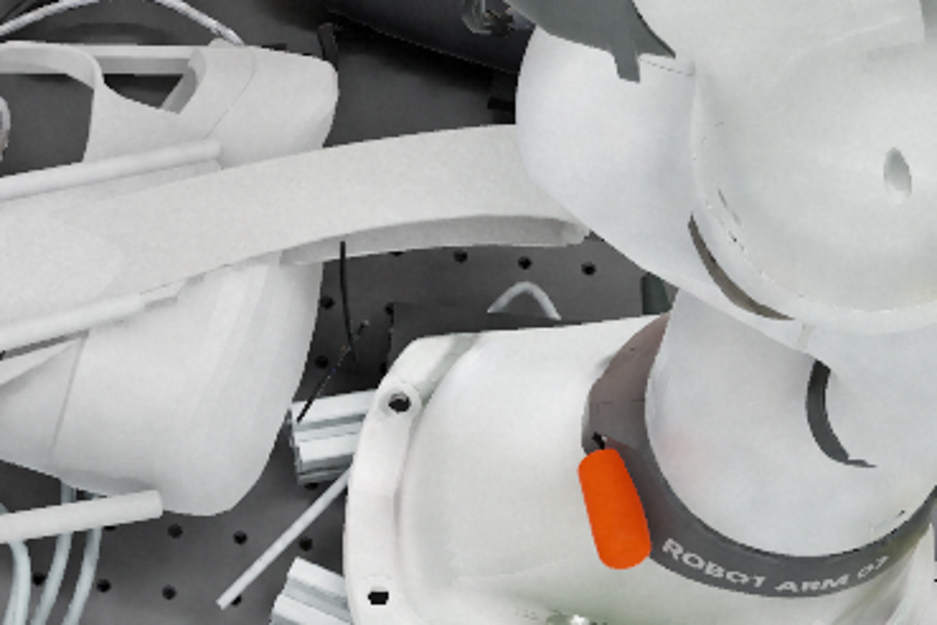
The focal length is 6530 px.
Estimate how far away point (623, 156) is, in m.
2.134
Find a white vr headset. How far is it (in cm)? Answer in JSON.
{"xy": [163, 270], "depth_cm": 244.9}
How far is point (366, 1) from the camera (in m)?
2.589
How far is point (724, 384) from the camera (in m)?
2.270
